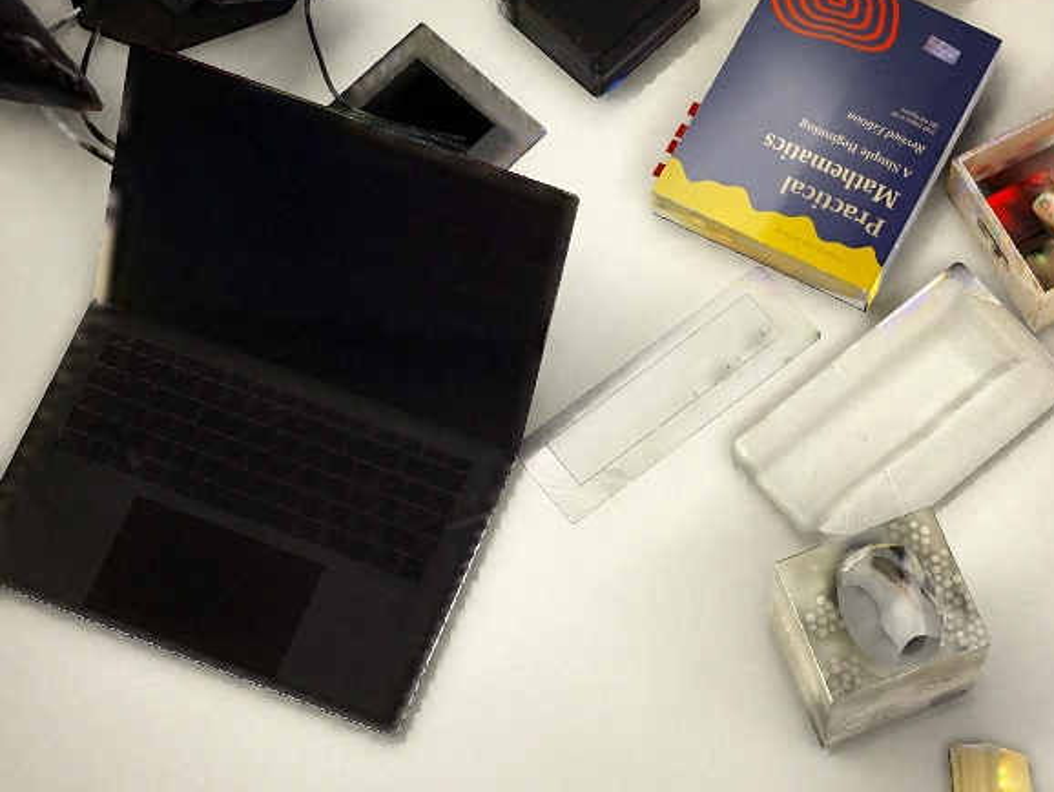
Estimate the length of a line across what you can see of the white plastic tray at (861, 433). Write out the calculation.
Real size ≈ 23.0 cm
Opposite edges: (782, 514), (1019, 321)
Size in the image = √((1019 − 782)² + (514 − 321)²) = 306 px
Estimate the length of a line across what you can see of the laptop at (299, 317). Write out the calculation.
Real size ≈ 40.6 cm
Opposite edges: (180, 656), (369, 120)
Size in the image = √((369 − 180)² + (656 − 120)²) = 568 px
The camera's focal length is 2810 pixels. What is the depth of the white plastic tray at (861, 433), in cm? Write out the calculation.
Depth = focal length × real size ÷ size in the image = 2810 × 23.0 ÷ 306 = 211.2 cm
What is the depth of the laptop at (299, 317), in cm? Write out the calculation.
Depth = focal length × real size ÷ size in the image = 2810 × 40.6 ÷ 568 = 200.9 cm
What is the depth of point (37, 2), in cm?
222.1
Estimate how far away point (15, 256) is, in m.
2.14
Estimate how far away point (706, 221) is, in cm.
211.9
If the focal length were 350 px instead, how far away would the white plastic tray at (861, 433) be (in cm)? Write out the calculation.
Depth = focal length × real size ÷ size in the image = 350 × 23.0 ÷ 306 = 26.3 cm
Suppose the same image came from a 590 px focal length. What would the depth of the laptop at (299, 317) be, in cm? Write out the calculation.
Depth = focal length × real size ÷ size in the image = 590 × 40.6 ÷ 568 = 42.2 cm
